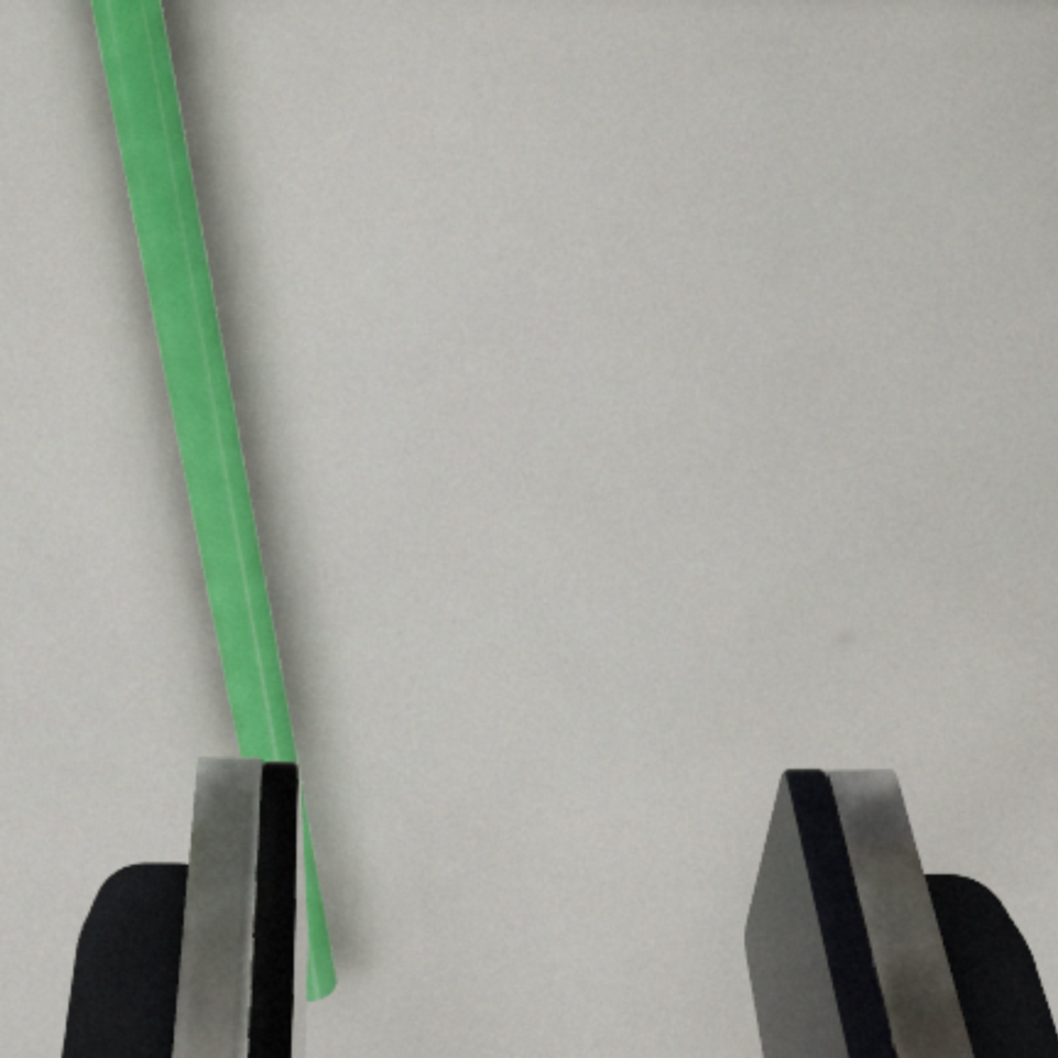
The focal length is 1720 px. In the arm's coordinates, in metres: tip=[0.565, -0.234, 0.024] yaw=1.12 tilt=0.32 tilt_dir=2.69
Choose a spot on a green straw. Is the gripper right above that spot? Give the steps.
Green straw: at (209, 449)
Going straight down, the gripper lands at: (455, 356)
Offset right in the picture ~ -0.031 m
Offset up in the picture ~ -0.009 m
Picture right, in the arm's axes = (cos(yaw), sin(yaw)) = (cos(1.12), sin(1.12)) = (0.436, 0.900)
Picture up, in the arm's axes = (-sin(yaw), cos(yaw)) = (-0.900, 0.436)
Move = offset right * picture right + offset up * picture up = -0.031 * (0.436, 0.900) + (-0.009) * (-0.900, 0.436) = (-0.005, -0.032) m
Target = tip + move = (0.565, -0.234) + (-0.005, -0.032) = (0.560, -0.266) m
Length of the move = sqrt((-0.005)**2 + (-0.032)**2) = 0.032 m
Lined up (within 0.02 m)? 0.032 >= 0.02, so no
